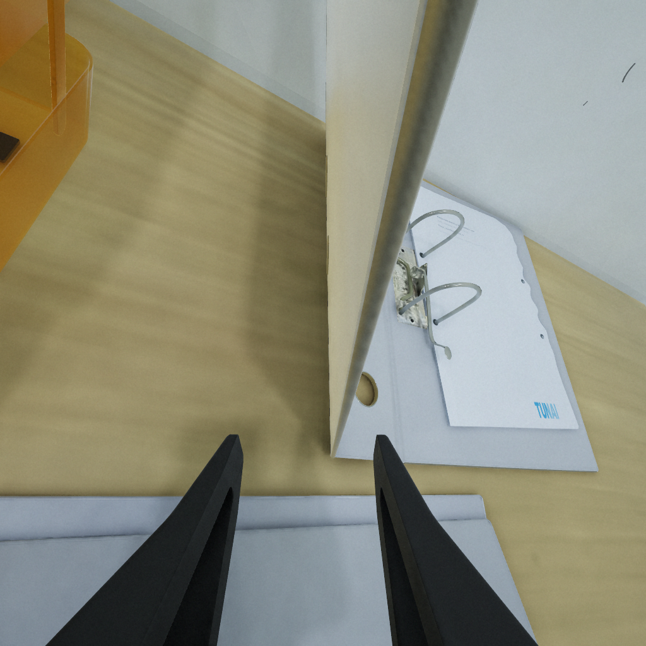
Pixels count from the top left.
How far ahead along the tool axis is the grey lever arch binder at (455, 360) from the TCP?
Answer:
Close to 0.183m.
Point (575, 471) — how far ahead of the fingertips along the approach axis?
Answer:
0.131m more.
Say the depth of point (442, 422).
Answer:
Looks like 0.310m.
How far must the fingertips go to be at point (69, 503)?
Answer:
About 0.138m.
